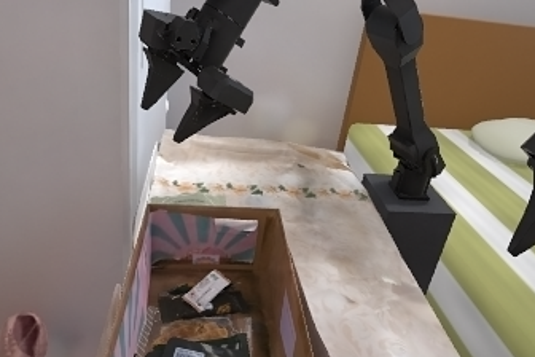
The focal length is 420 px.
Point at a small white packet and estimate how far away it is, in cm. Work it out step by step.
Position in the image: (199, 297)
Edges: (191, 304), (221, 274)
Span in pixels = sqrt((221 - 191)^2 + (304 - 274)^2) = 42 px
Real span: about 5.1 cm
Depth = focal length * real span / span in pixels = 420 * 5.1 / 42 = 51.0 cm
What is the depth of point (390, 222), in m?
0.79
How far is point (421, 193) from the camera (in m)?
0.83
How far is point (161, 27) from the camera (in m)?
0.43
